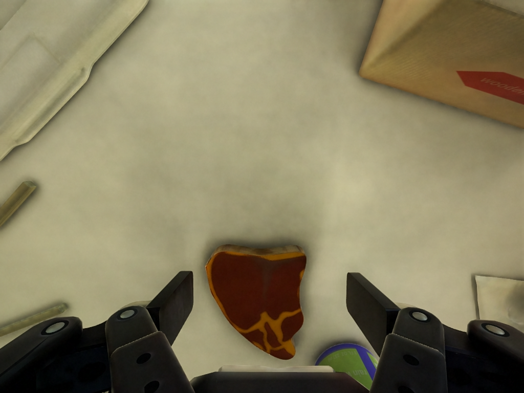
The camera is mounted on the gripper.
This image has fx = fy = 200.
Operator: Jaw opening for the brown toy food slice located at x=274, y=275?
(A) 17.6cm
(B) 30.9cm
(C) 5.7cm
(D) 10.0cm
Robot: (C)
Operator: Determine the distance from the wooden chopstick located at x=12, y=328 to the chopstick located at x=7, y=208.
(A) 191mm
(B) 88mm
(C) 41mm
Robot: (B)
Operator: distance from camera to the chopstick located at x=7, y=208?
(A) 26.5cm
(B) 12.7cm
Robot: (B)
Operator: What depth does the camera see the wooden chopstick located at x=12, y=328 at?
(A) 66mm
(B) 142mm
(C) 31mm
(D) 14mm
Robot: (B)
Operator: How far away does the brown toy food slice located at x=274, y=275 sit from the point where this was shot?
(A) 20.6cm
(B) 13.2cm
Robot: (B)
